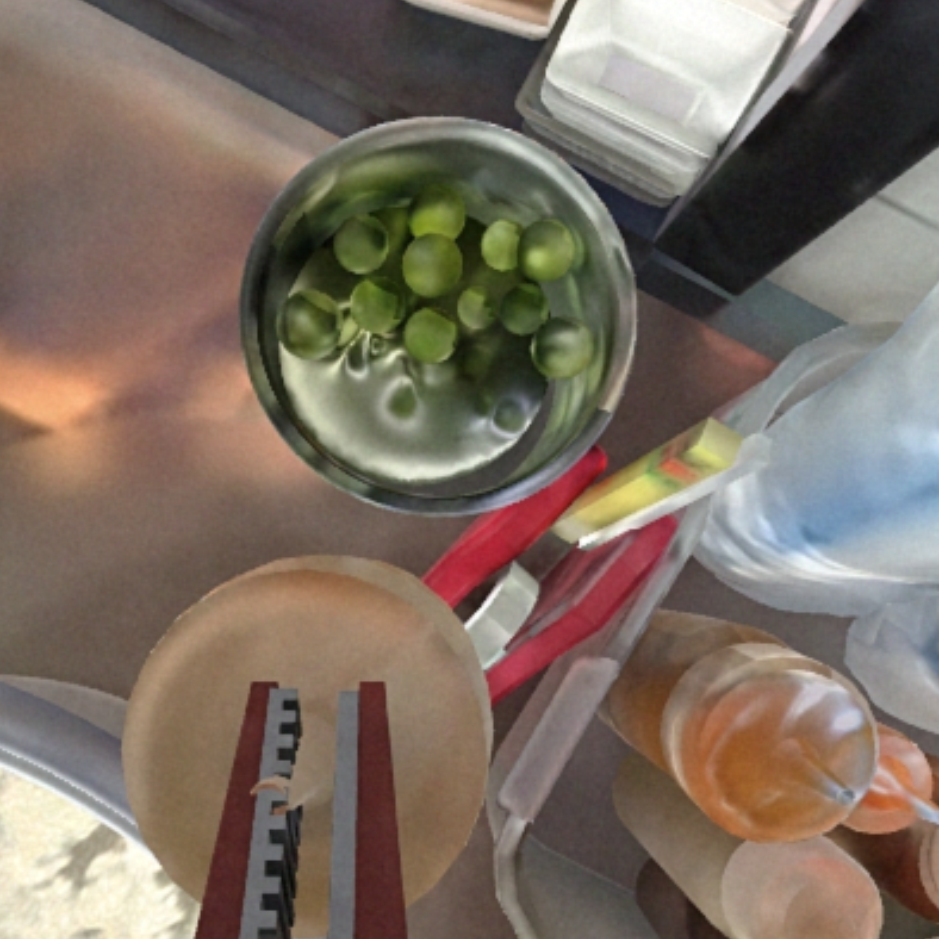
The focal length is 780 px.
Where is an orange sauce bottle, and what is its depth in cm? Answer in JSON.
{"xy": [801, 778], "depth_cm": 24.3}
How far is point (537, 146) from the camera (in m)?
0.308
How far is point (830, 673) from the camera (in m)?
0.260
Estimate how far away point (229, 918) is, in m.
0.090
